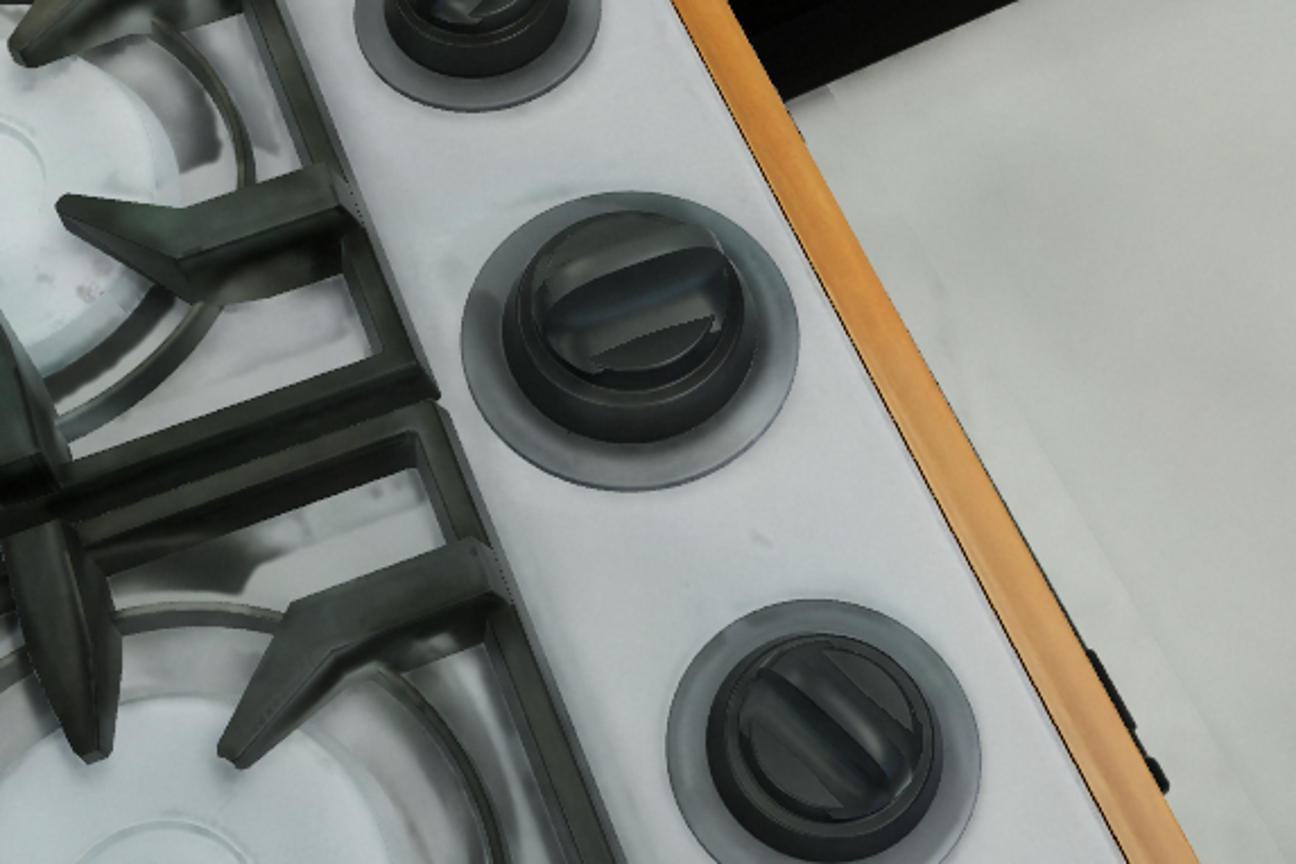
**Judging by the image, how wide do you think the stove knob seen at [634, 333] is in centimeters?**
Approx. 4.4 centimeters

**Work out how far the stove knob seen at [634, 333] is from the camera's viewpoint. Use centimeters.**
Approx. 26.5 centimeters

